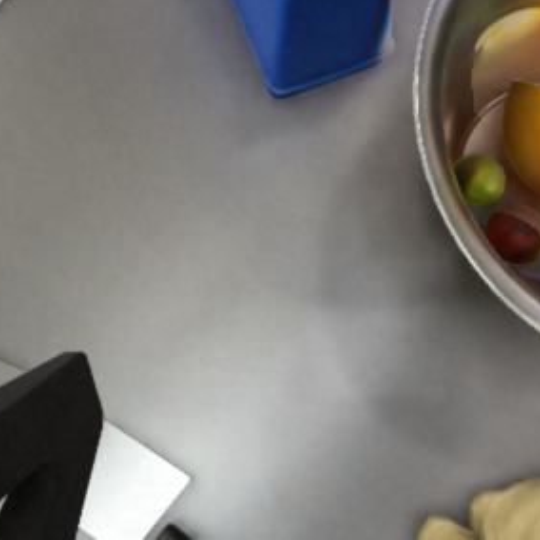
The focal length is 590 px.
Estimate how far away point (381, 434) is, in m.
0.28
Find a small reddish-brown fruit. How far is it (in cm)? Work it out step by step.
Location: (510, 229)
Opposite edges: (499, 207), (537, 260)
Apparent size = √((537 − 499)² + (260 − 207)²) = 65 px
Real size ≈ 2.9 cm
Distance = focal length × real size ÷ apparent size = 590 × 2.9 ÷ 65 = 26.3 cm
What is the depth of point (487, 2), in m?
0.22
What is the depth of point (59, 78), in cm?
28.4
